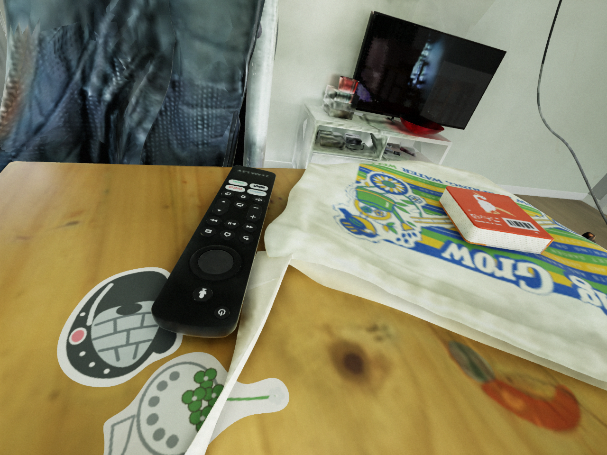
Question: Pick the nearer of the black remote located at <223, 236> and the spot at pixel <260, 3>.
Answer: black remote located at <223, 236>

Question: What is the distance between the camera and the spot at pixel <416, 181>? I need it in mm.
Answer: 328

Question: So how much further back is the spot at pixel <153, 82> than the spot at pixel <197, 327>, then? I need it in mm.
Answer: 229

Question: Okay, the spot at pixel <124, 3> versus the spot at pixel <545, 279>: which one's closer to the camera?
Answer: spot at pixel <545, 279>

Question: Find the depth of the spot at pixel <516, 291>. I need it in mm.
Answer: 200

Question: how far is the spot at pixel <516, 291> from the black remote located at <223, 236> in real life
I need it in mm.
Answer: 207

